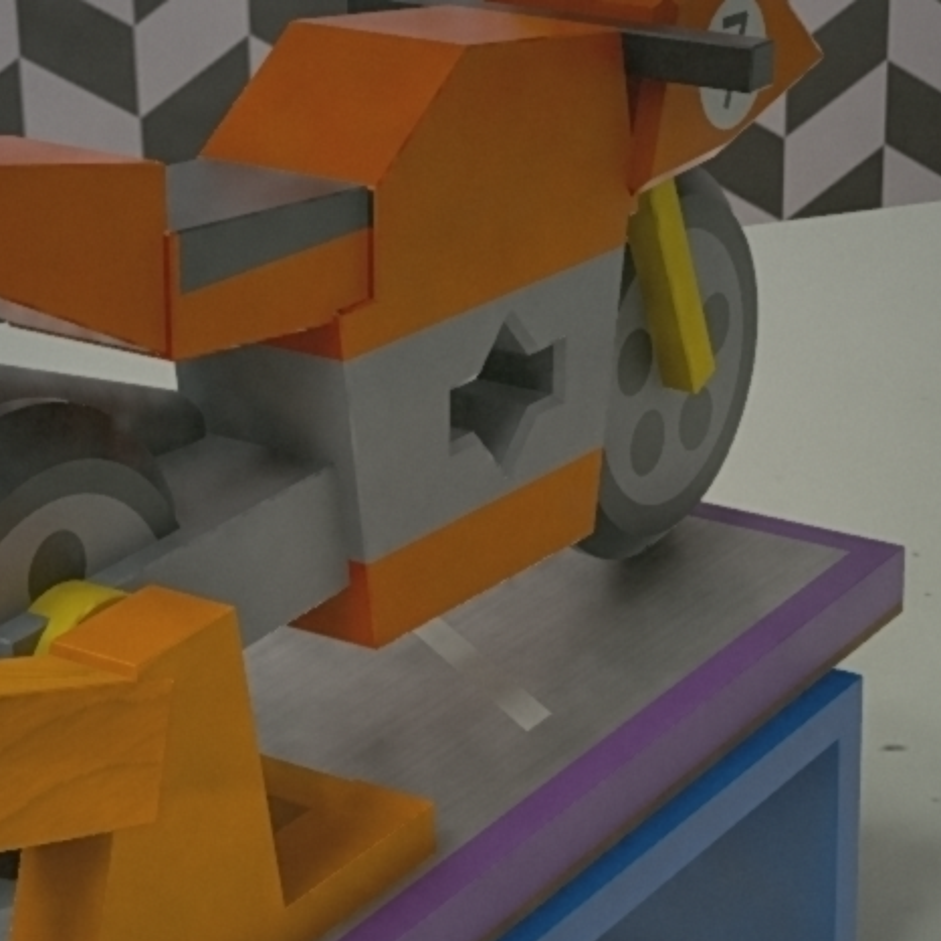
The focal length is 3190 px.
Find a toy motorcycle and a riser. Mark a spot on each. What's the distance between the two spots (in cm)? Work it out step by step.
Toy motorcycle: at (439, 419), depth ≈ 32.3 cm
Riser: at (653, 903), depth ≈ 39.9 cm
Gap across the image ≈ 6.2 cm
Depth gap = 39.9 - 32.3 = 7.6 cm
Total distance = sqrt(gap across the image^2 + depth gap^2) = sqrt(6.2^2 + 7.6^2) = 9.8 cm
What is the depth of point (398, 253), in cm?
31.1
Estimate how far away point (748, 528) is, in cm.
39.3
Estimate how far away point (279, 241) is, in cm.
29.6
